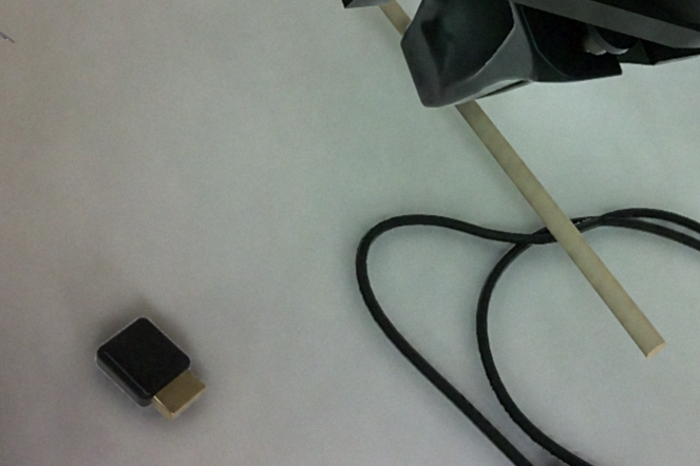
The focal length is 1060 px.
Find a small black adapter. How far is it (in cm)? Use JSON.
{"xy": [147, 354], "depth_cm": 27.7}
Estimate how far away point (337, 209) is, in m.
0.34
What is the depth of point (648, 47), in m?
0.23
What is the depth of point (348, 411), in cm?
29.5
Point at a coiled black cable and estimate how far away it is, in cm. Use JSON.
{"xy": [362, 271], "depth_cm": 32.1}
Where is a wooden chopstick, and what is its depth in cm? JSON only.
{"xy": [484, 125], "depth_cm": 27.1}
